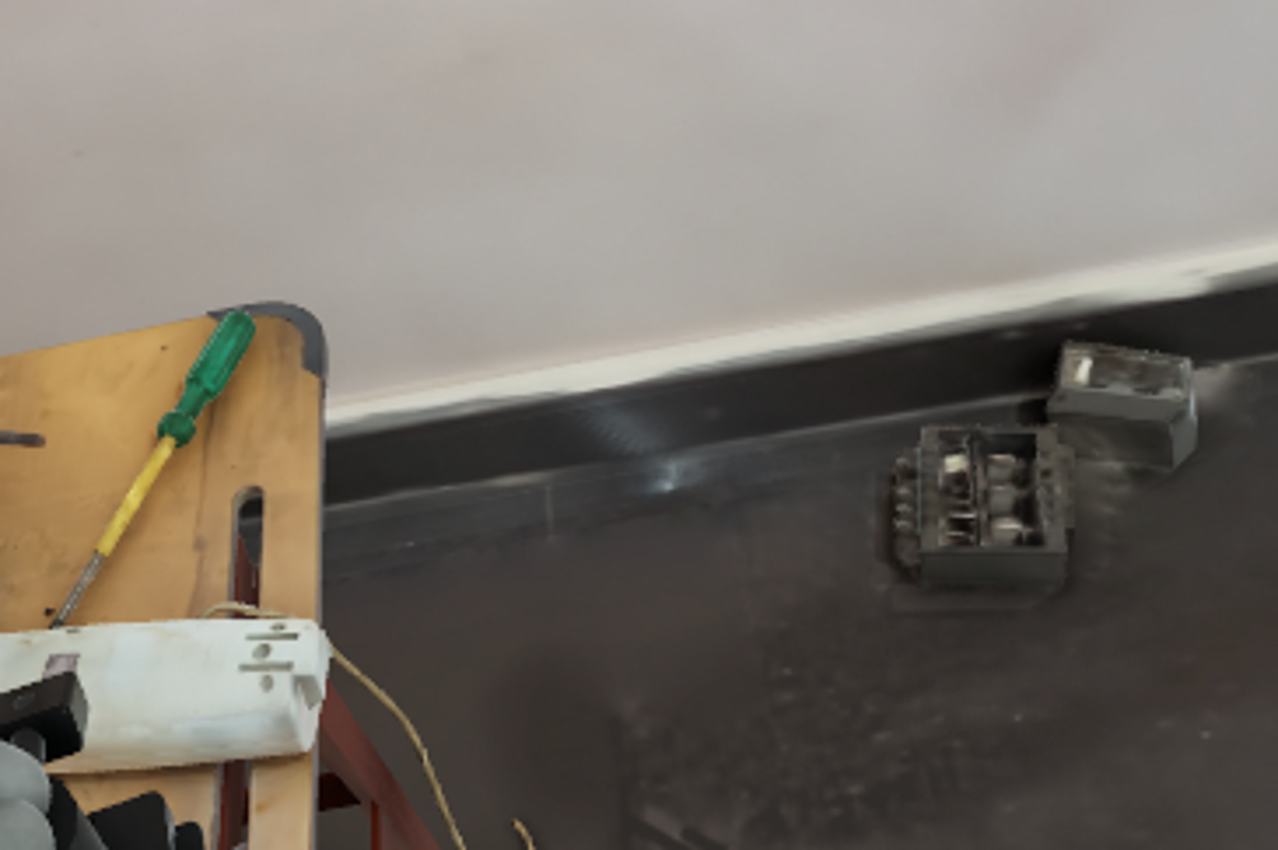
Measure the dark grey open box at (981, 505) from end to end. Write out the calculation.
Real size ≈ 14.7 cm
Opposite edges: (896, 505), (1074, 505)
Size in the image = 1074 - 896 = 178 px
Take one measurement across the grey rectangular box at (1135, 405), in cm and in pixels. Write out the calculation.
Real size ≈ 11.9 cm
Opposite edges: (1050, 398), (1193, 411)
Size in the image = sqrt((1193 - 1050)^2 + (411 - 398)^2) = 144 px
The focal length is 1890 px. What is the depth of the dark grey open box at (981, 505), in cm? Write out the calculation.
Depth = focal length * real size / size in the image = 1890 * 14.7 / 178 = 156.1 cm
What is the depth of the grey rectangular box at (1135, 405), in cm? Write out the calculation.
Depth = focal length * real size / size in the image = 1890 * 11.9 / 144 = 156.2 cm
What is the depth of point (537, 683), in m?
1.580
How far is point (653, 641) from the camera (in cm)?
159.3
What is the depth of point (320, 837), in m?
1.501
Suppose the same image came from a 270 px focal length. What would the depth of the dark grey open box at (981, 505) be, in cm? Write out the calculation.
Depth = focal length * real size / size in the image = 270 * 14.7 / 178 = 22.3 cm
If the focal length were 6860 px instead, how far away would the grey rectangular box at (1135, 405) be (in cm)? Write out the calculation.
Depth = focal length * real size / size in the image = 6860 * 11.9 / 144 = 566.9 cm
